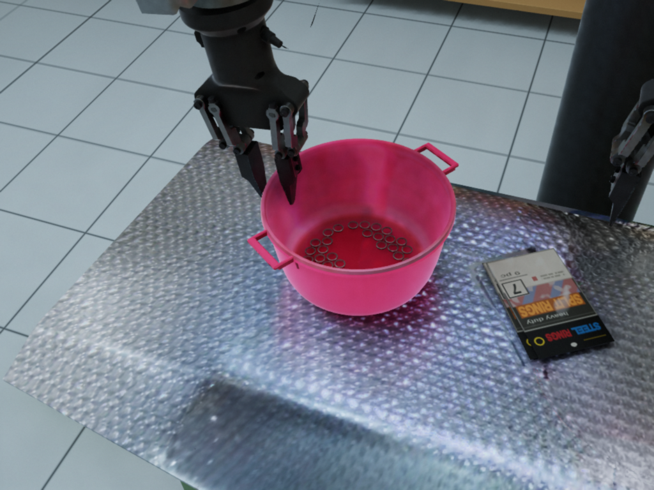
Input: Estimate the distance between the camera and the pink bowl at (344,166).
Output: 66 cm
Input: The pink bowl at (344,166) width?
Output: 17 cm
